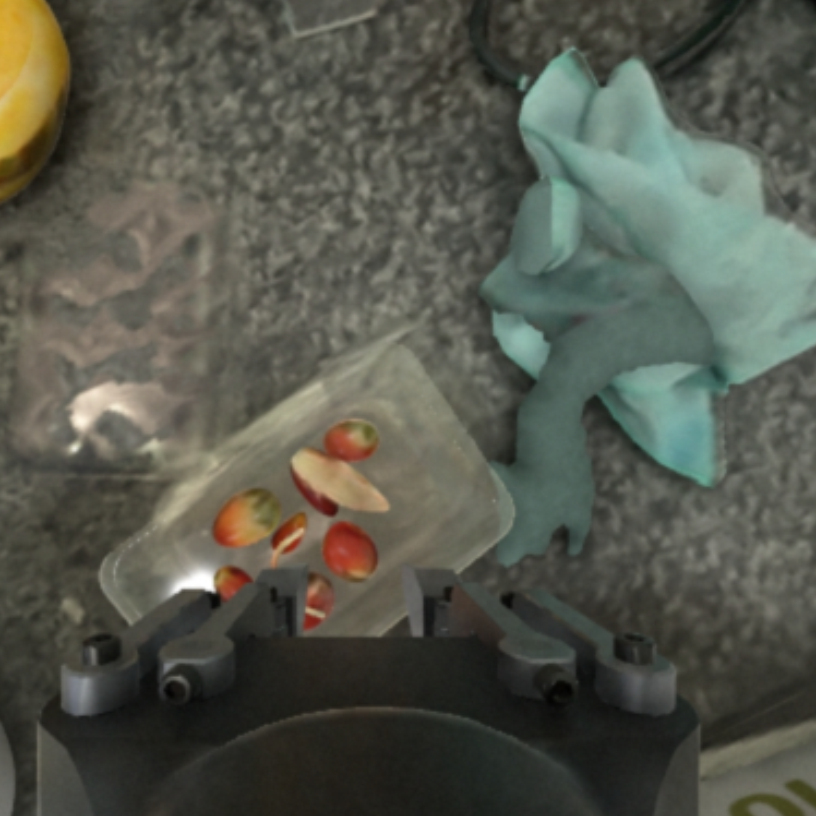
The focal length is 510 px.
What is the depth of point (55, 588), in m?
0.230
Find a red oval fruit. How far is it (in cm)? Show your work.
Position in the image: (352, 557)
Opposite edges: (351, 521), (351, 582)
Apparent span = 582 − 521 = 61 px
Physical span ≈ 2.5 cm
Depth = focal length × physical span ÷ apparent span = 510 × 2.5 ÷ 61 = 20.9 cm
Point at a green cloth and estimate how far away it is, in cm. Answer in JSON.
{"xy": [633, 273], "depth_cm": 20.8}
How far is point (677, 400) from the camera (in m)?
0.218
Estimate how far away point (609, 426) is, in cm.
23.3
